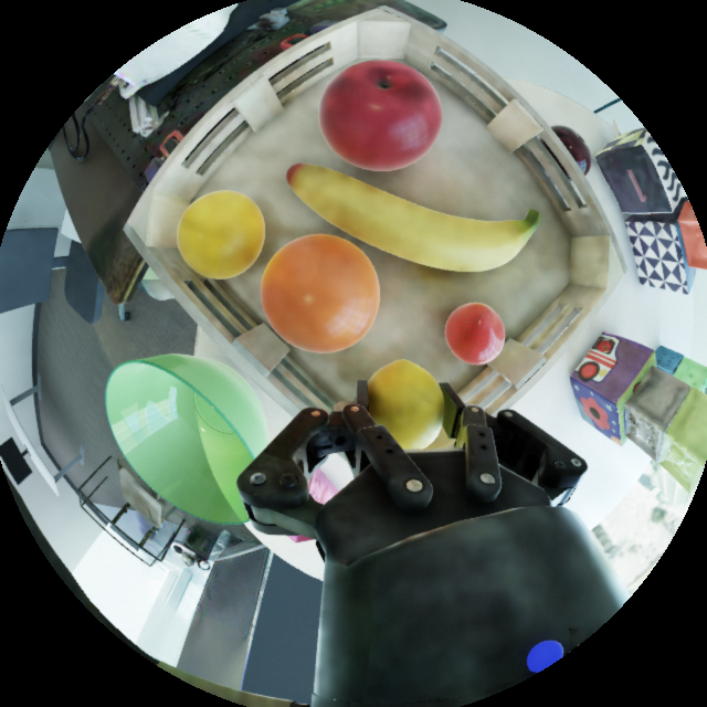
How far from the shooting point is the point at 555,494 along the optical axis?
67 mm

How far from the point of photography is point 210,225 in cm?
11.7

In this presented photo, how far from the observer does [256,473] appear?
7.4 centimetres

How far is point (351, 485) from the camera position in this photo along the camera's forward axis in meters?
0.077

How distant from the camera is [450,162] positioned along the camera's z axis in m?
0.148

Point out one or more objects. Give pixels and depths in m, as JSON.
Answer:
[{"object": "red strawberry", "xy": [479, 330], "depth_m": 0.145}, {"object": "red apple", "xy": [390, 102], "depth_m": 0.079}, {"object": "orange fruit", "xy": [304, 296], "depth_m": 0.114}, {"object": "yellow fruit", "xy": [213, 225], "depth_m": 0.118}, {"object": "green bowl", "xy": [197, 400], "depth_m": 0.219}, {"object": "yellow banana", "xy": [393, 221], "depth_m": 0.132}]

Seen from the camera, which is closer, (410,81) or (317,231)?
(410,81)

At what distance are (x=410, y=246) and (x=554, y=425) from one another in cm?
26.0

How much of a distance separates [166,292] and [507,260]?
1.101 meters

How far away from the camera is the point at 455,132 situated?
5.43 inches

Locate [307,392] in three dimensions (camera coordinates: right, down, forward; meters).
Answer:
(-0.033, 0.028, 0.181)

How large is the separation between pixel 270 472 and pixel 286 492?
0.035 ft

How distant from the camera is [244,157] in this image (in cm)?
15.0

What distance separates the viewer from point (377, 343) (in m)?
0.194

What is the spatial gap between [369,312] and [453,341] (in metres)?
0.067

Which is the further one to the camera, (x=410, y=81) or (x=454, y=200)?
(x=454, y=200)

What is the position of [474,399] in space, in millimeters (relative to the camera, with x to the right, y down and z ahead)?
(94, 36, 181)
